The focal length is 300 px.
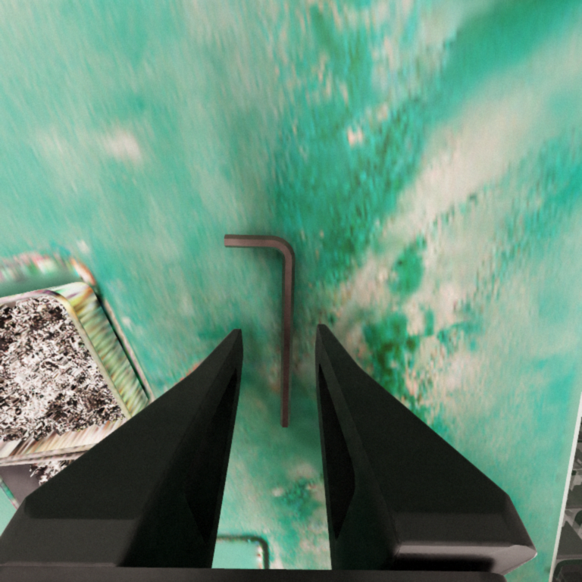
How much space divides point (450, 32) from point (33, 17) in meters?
0.137

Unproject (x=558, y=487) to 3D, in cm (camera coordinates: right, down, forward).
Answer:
(15.7, 11.5, 17.6)

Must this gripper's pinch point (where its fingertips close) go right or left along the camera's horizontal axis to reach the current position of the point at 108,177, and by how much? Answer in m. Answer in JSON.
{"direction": "left", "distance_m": 0.066}

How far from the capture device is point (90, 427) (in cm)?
15.0

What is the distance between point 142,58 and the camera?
10.3cm

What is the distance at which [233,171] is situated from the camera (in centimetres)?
11.5

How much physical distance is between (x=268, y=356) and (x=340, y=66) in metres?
0.120

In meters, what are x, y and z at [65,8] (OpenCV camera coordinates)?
(-0.074, -0.092, 0.098)

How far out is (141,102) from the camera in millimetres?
107

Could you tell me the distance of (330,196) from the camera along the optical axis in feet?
0.388

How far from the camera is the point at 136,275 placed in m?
0.131

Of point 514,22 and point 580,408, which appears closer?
point 514,22

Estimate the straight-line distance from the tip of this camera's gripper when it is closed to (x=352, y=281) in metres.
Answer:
0.041

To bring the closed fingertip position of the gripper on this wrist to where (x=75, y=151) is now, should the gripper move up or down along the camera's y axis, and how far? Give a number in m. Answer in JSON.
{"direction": "up", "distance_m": 0.071}

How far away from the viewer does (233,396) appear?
0.339 ft

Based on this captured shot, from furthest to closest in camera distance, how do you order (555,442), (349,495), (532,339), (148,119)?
(555,442), (532,339), (148,119), (349,495)

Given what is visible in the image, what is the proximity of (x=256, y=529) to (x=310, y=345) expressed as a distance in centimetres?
14.1

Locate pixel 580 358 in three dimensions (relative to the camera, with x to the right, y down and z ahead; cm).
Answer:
(13.8, 3.2, 14.4)

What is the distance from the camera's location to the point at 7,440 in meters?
0.150

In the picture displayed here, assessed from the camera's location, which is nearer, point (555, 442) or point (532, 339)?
point (532, 339)

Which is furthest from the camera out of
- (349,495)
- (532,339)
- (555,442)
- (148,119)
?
(555,442)

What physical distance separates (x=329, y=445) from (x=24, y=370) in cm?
13.7

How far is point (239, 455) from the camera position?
0.170 meters

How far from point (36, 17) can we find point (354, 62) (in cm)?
10.6

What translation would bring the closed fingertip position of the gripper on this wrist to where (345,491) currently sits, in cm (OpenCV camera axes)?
(2.0, 3.9, -3.1)

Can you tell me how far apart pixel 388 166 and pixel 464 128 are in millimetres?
29

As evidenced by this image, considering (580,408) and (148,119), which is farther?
(580,408)
